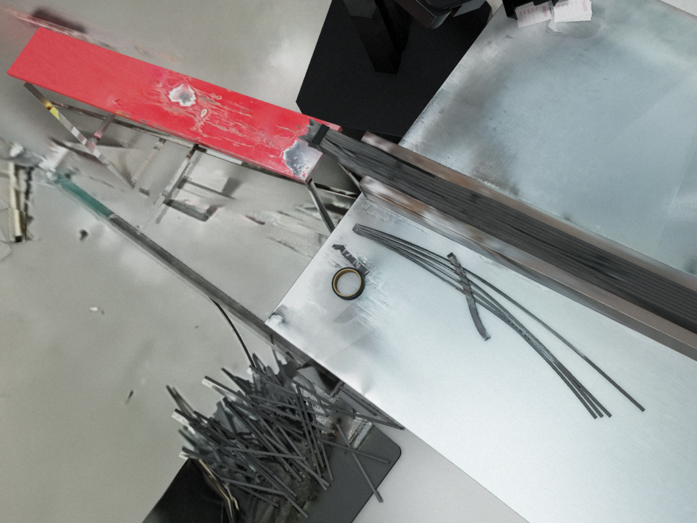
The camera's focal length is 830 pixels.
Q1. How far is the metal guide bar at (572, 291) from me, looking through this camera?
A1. about 1.93 metres

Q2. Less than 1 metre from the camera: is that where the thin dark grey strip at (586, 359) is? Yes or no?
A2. no

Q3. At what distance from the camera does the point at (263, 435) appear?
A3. about 2.91 metres

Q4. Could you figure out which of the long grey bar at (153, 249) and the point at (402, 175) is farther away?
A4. the long grey bar at (153, 249)

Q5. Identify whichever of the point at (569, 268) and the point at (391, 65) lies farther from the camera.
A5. the point at (391, 65)

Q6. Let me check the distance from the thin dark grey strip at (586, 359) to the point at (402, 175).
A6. about 0.63 metres

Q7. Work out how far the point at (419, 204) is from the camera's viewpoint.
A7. about 2.08 metres

